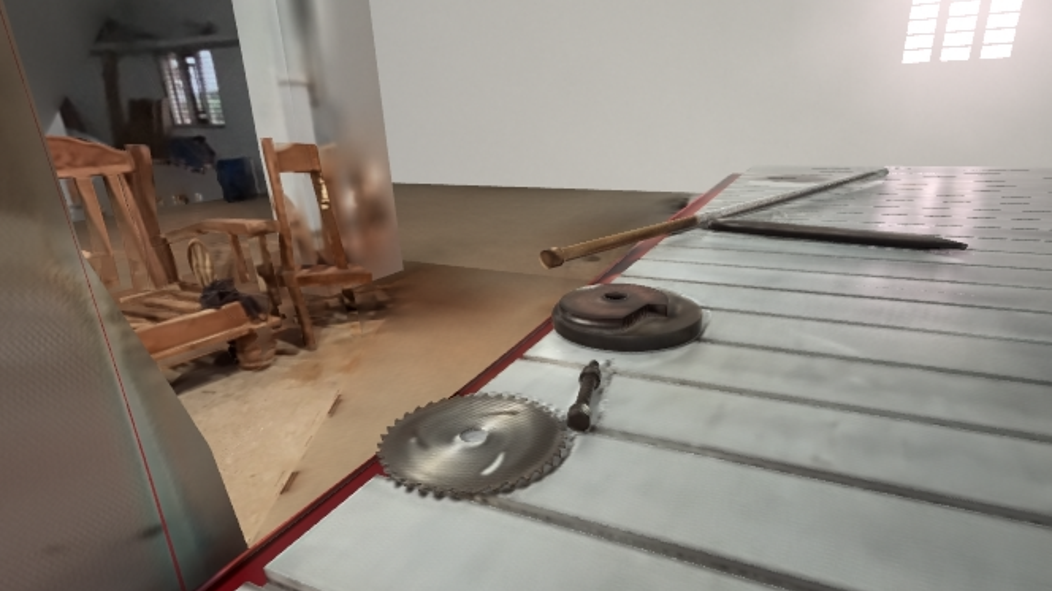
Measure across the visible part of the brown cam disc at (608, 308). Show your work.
Actual span ≈ 9.8 cm
Edges: (559, 308), (668, 308)
Span in pixels = 668 − 559 = 109 px
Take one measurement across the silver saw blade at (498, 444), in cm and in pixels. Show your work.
Actual span ≈ 11.6 cm
Edges: (377, 444), (565, 444)
Span in pixels = 565 − 377 = 188 px
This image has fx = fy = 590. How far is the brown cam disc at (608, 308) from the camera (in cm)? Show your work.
Depth = focal length × actual span / span in pixels = 590 × 9.8 / 109 = 53.0 cm
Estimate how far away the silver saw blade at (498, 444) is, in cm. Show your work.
Depth = focal length × actual span / span in pixels = 590 × 11.6 / 188 = 36.4 cm
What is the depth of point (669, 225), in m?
0.923
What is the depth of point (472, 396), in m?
0.417
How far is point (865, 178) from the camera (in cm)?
141.7
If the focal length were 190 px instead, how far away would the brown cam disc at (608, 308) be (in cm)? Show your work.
Depth = focal length × actual span / span in pixels = 190 × 9.8 / 109 = 17.1 cm
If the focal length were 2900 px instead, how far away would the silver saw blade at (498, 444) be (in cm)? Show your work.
Depth = focal length × actual span / span in pixels = 2900 × 11.6 / 188 = 178.9 cm
